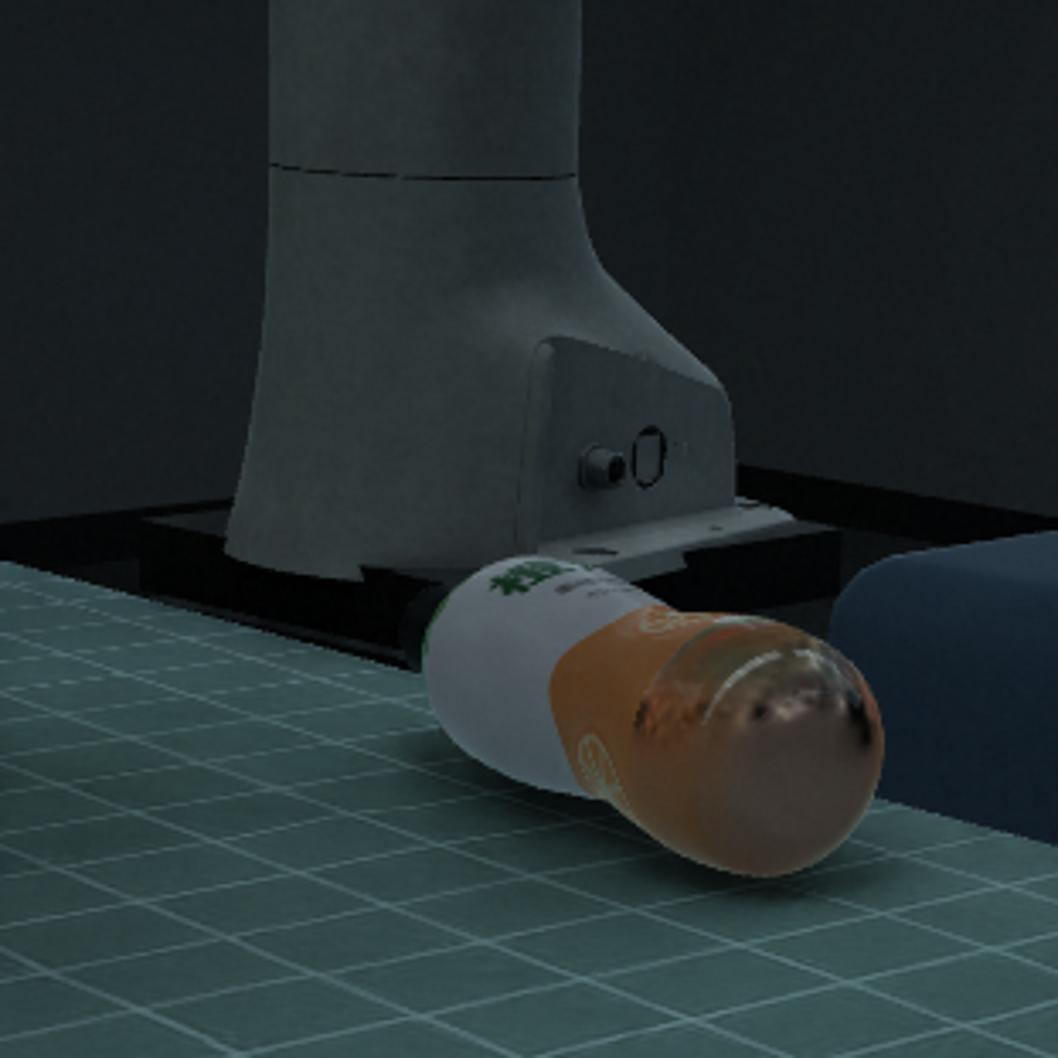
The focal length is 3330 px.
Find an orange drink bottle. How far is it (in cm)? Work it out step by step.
Pixel: (688, 746)
Opposite edges: (613, 806), (690, 612)
Apparent size = √((690 - 613)² + (806 - 612)²) = 209 px
True size ≈ 5.5 cm
Distance = focal length · true size / apparent size = 3330 · 5.5 / 209 = 87.6 cm
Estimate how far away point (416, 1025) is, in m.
0.738
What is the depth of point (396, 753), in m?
0.993
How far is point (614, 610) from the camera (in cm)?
90.9
